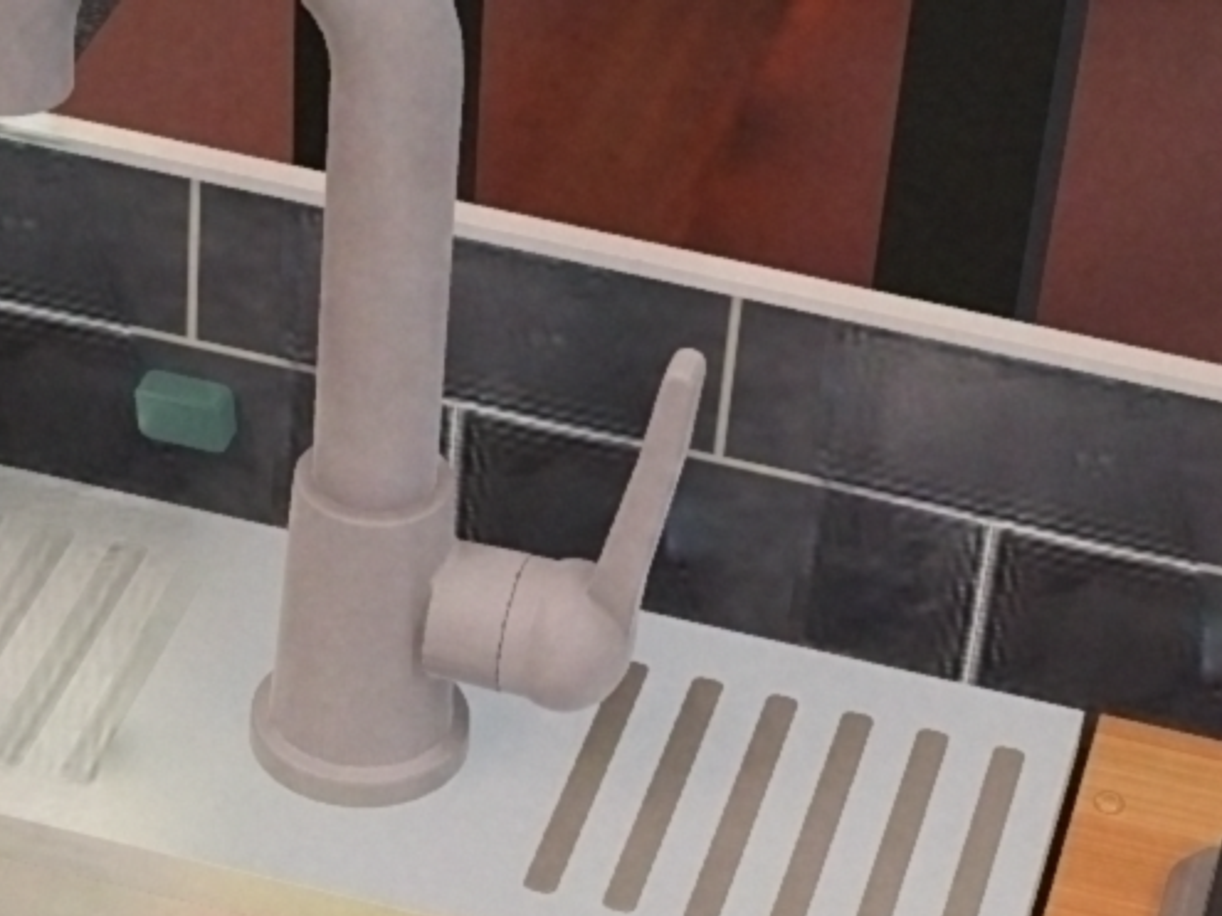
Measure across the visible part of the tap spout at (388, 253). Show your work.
Real span: about 2.6 cm
Opposite edges: (323, 256), (451, 252)
Span in pixels = sqrt((451 - 323)^2 + (256 - 252)^2) = 128 px
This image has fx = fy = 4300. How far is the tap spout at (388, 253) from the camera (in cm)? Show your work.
Depth = focal length * real span / span in pixels = 4300 * 2.6 / 128 = 87.3 cm
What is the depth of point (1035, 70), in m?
1.830
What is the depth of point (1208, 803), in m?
0.972
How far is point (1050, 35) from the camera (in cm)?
181.8
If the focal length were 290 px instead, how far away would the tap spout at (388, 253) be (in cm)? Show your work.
Depth = focal length * real span / span in pixels = 290 * 2.6 / 128 = 5.9 cm
